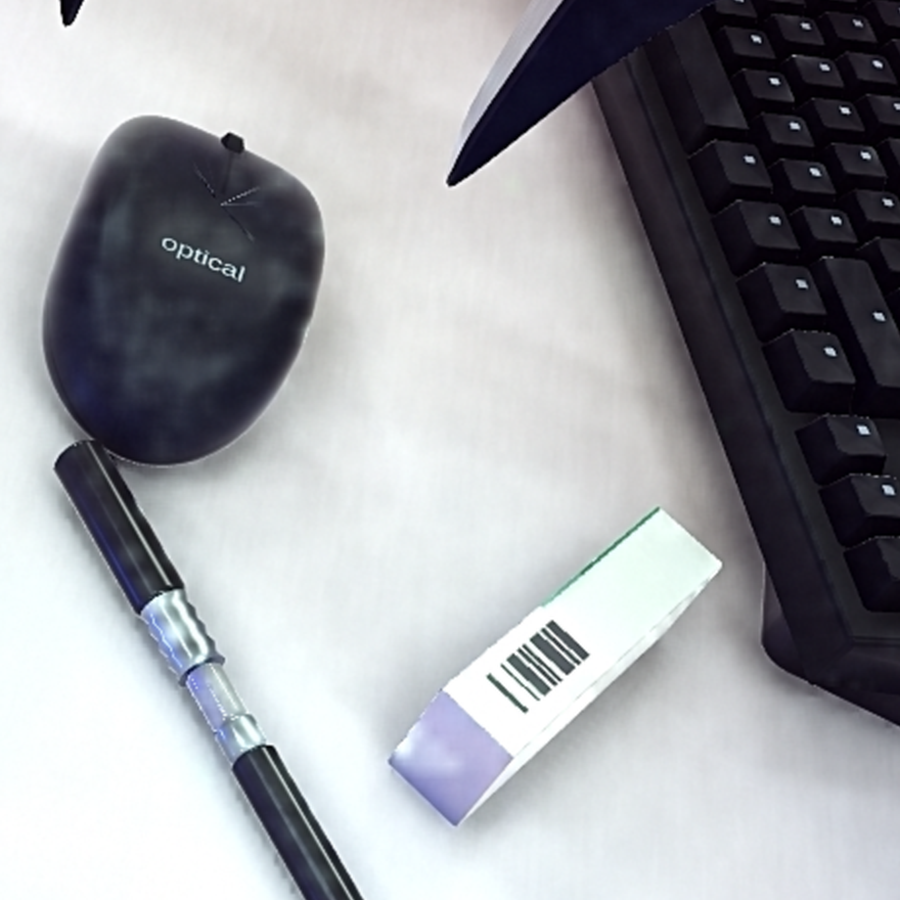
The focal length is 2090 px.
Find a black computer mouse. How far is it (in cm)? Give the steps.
Location: (173, 315)
Endpoints: (54, 255), (304, 338)
Apparent size = √((304 - 54)² + (338 - 255)²) = 263 px
Physical size ≈ 5.8 cm
Distance from the camera = focal length × physical size / apparent size = 2090 × 5.8 / 263 = 46.1 cm
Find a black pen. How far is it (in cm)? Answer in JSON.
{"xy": [261, 785], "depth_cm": 41.0}
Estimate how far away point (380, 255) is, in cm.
54.1
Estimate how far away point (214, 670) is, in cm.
42.1
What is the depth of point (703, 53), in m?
0.586
